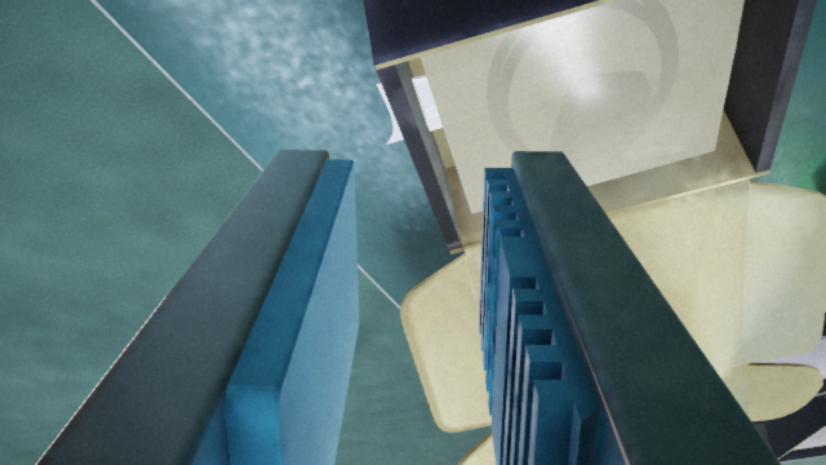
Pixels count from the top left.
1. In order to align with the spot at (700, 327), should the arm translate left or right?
My answer: right.
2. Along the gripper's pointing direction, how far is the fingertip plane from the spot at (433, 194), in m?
Approximately 0.122m.
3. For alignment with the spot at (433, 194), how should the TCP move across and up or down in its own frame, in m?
Move 0.003m to the right and 0.036m down.
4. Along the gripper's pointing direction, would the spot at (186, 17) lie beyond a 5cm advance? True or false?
True.
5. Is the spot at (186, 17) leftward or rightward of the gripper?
That's left.
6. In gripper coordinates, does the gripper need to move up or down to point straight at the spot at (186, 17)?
The gripper should go up.
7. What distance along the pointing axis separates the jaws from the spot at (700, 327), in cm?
I'd say 15.9cm.
